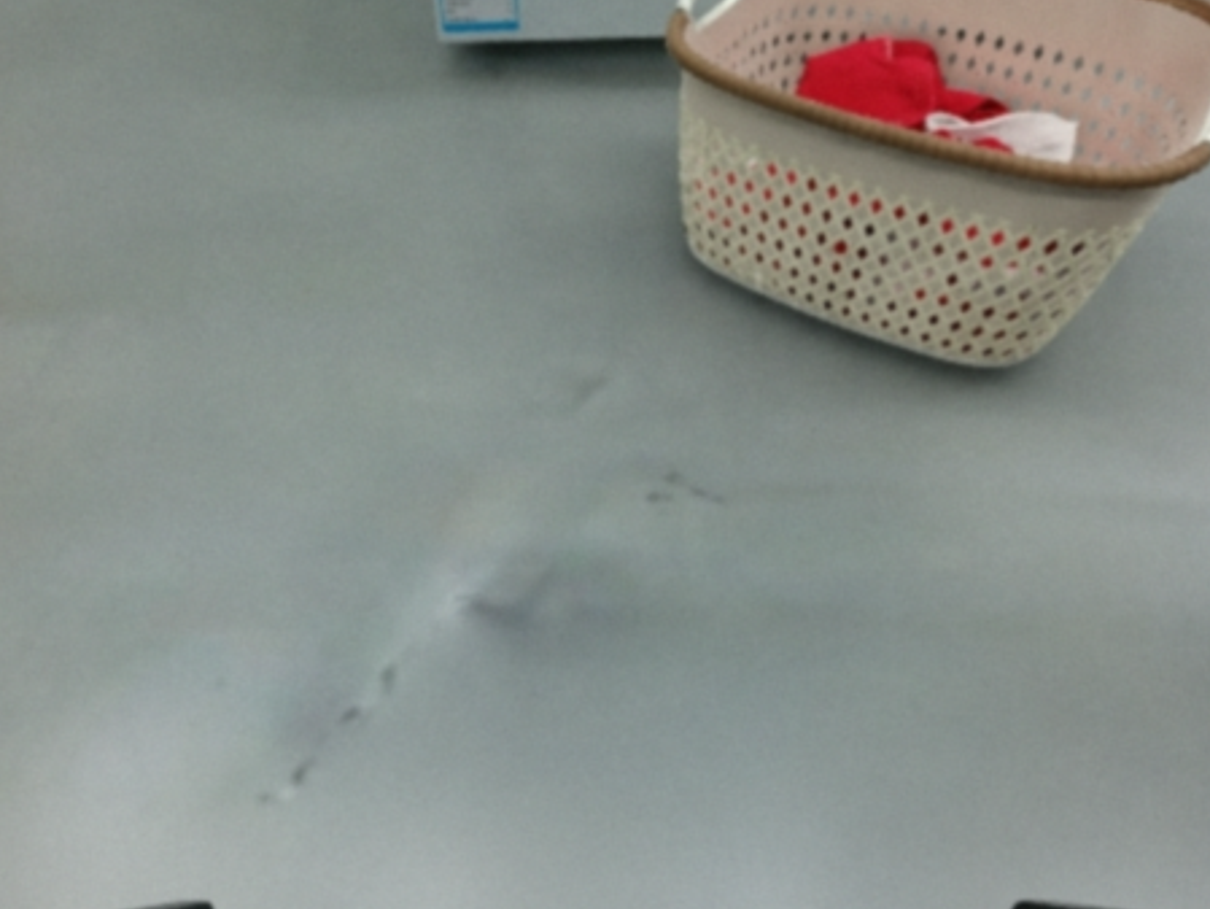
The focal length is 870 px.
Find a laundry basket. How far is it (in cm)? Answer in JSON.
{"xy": [1108, 28], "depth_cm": 53.4}
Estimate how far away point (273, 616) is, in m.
0.45
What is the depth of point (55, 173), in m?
0.71
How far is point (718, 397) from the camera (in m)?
0.53
